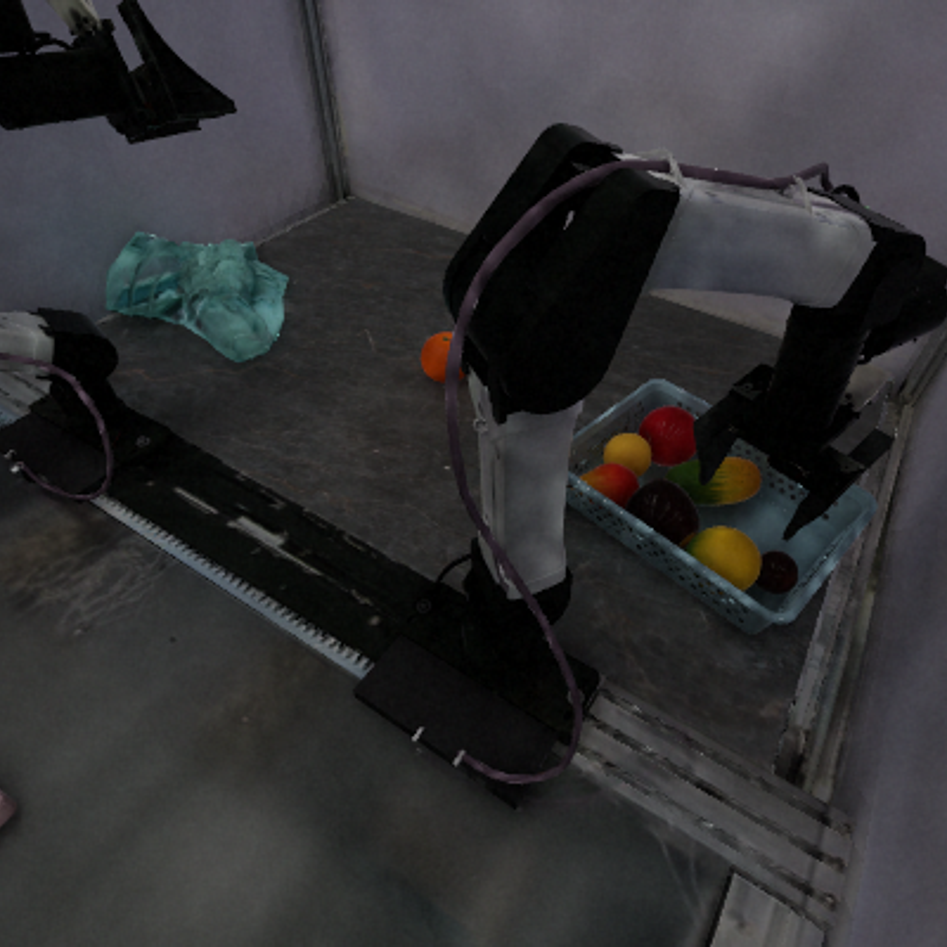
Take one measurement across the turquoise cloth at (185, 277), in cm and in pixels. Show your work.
Physical span ≈ 28.9 cm
Edge pixels: (121, 252), (284, 318)
Apparent span = √((284 - 121)² + (318 - 252)²) = 176 px
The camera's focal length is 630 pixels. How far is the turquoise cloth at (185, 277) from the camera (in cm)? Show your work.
Depth = focal length × physical span / apparent span = 630 × 28.9 / 176 = 103.4 cm
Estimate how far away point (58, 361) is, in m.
0.718
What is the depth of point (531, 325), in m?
0.301
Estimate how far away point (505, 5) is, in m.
1.017
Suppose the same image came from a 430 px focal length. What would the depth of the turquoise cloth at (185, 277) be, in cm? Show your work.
Depth = focal length × physical span / apparent span = 430 × 28.9 / 176 = 70.6 cm
